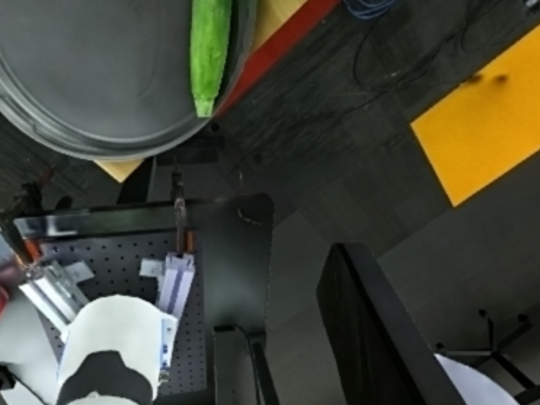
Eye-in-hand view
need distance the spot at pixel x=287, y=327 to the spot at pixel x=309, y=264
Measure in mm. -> Close to 497 millimeters.
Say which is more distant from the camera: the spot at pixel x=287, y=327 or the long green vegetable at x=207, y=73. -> The spot at pixel x=287, y=327, by depth.
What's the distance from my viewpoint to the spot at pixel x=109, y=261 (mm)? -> Depth: 431 millimeters.
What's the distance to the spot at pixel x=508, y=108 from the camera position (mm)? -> Its depth is about 1569 millimeters.
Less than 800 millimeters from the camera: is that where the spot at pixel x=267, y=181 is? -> no
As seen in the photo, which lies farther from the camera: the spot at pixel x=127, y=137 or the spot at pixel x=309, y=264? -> Looks like the spot at pixel x=309, y=264.
